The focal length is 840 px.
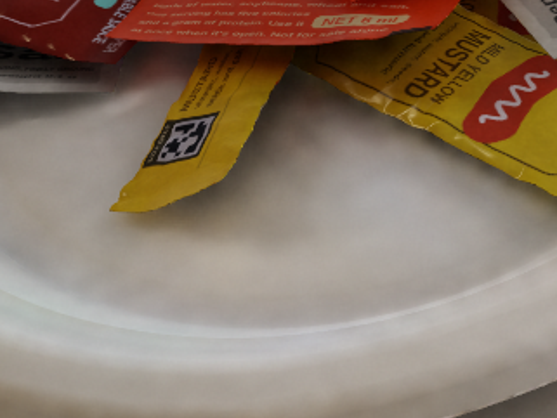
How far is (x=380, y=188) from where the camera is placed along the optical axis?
0.541 ft

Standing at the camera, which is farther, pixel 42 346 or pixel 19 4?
pixel 19 4

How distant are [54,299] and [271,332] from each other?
3.8cm

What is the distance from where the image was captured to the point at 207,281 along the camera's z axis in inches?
6.22

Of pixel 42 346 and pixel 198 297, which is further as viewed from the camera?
pixel 198 297

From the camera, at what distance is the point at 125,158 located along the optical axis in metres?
0.184

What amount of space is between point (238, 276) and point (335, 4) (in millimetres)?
68

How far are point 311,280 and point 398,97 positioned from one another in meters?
0.047

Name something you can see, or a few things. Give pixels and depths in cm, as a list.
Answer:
- white pepper sachet (547, 0): 18.2 cm
- small yellow sachet (188, 156): 17.1 cm

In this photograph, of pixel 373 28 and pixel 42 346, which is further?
pixel 373 28

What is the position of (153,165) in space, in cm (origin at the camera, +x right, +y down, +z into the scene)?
(-2.4, -0.9, 17.6)

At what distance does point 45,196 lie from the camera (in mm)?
181

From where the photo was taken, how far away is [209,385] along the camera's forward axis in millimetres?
119

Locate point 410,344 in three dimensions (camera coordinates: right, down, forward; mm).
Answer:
(18, 19, 116)

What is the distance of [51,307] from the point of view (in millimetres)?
143

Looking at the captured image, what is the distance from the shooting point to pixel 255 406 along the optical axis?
115 mm

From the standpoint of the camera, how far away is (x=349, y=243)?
15.7cm

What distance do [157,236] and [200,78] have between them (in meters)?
0.041
